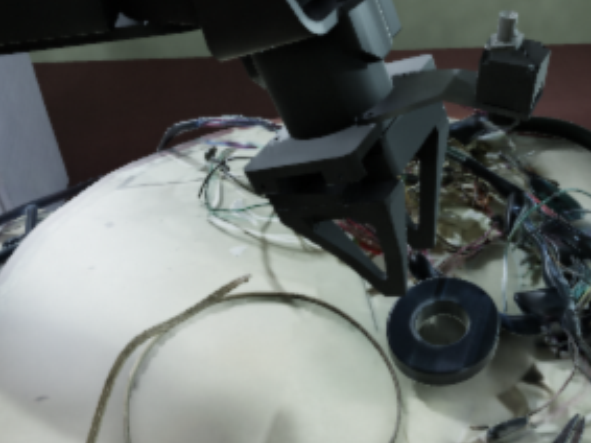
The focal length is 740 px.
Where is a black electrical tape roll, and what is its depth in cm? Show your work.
Position in the image: (414, 350)
Edge pixels: (386, 331), (499, 331)
Span in pixels = 499 - 386 = 113 px
Physical span ~ 7.0 cm
Distance = focal length * physical span / span in pixels = 740 * 7.0 / 113 = 45.8 cm
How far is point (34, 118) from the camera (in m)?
2.050
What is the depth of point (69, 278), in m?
0.518
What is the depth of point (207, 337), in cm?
48.4
